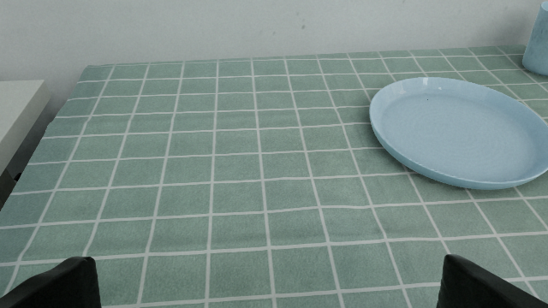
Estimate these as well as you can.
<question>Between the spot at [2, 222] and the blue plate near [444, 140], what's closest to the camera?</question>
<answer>Pretty sure it's the spot at [2, 222].</answer>
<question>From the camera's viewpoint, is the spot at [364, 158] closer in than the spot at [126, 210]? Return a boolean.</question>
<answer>False</answer>
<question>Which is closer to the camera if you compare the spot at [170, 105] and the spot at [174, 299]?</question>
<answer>Closer: the spot at [174, 299]</answer>
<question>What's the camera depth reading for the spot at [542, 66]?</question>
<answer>That's 50.0 cm.</answer>
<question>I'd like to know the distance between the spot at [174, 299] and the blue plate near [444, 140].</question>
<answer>Straight line: 30.5 cm.</answer>
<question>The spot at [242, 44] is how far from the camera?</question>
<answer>53.0 cm.</answer>
